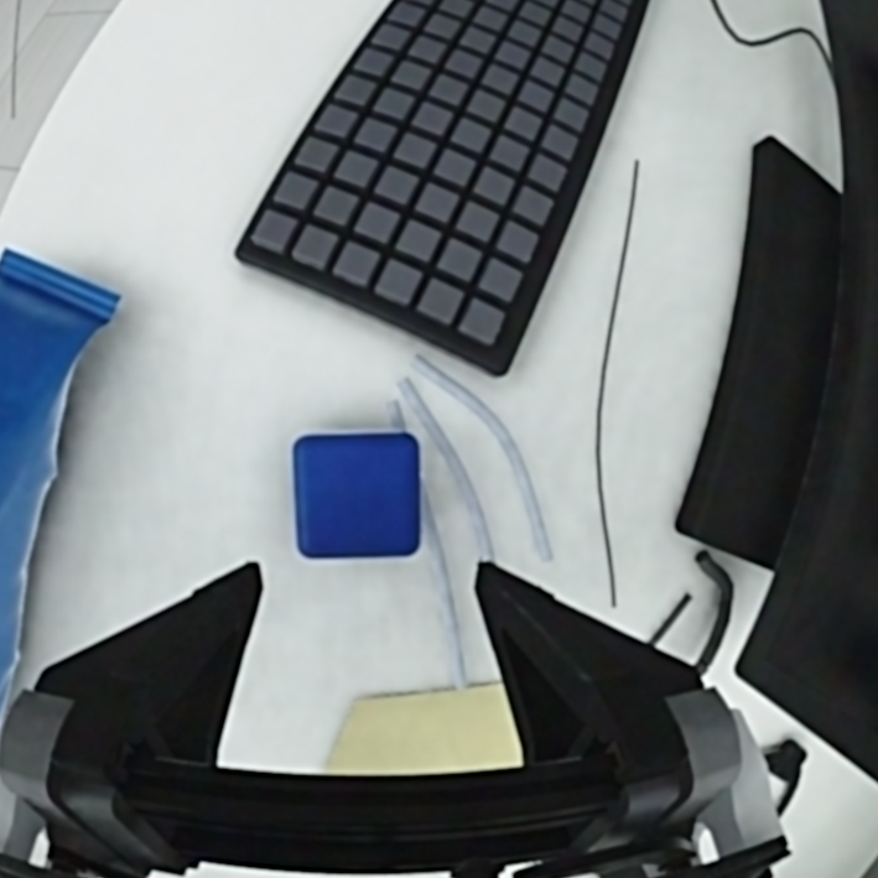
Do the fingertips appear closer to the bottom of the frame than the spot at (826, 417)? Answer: Yes.
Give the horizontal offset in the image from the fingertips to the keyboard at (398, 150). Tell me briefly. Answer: About 12 millimetres to the right, I think.
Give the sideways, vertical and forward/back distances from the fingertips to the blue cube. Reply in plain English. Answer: To get to the blue cube: 5 millimetres to the left, 1 millimetre up and 30 millimetres forward.
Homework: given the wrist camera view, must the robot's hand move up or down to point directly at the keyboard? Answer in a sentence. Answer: It has to go up to point at the keyboard.
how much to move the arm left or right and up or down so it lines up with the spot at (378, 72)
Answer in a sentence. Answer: Translate 4 millimetres to the right and 163 millimetres up.
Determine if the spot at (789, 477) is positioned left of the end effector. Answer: no
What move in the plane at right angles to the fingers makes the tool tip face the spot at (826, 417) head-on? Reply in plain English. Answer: Needs 202 millimetres to the right and 42 millimetres up to point at the spot at (826, 417).
